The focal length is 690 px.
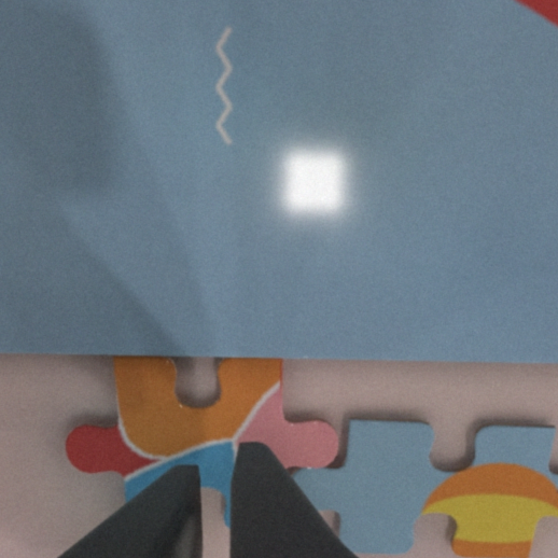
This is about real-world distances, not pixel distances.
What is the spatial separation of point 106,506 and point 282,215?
5.0cm

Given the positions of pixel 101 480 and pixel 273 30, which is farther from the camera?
pixel 101 480

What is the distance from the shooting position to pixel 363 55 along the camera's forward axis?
0.073 meters

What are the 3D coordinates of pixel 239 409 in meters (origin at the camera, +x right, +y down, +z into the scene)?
(-0.005, 0.017, 0.090)

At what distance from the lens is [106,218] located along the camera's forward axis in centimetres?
7.9

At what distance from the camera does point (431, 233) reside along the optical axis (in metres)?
0.080

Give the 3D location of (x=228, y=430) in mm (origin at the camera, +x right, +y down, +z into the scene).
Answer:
(-7, 20, 91)

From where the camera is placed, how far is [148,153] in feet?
0.251

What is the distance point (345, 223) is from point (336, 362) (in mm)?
20

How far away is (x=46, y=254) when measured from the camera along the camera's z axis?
80 millimetres

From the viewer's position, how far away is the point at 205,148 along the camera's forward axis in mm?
76

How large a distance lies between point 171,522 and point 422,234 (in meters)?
0.042

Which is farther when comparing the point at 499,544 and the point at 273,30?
the point at 499,544

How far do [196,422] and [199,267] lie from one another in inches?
0.89

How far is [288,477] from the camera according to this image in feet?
0.200

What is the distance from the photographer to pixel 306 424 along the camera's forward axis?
0.091 meters

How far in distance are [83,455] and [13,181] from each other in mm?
38

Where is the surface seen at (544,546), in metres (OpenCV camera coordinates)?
(0.038, 0.039, 0.100)

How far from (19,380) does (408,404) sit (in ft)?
0.169

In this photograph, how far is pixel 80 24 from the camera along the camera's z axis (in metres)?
0.072
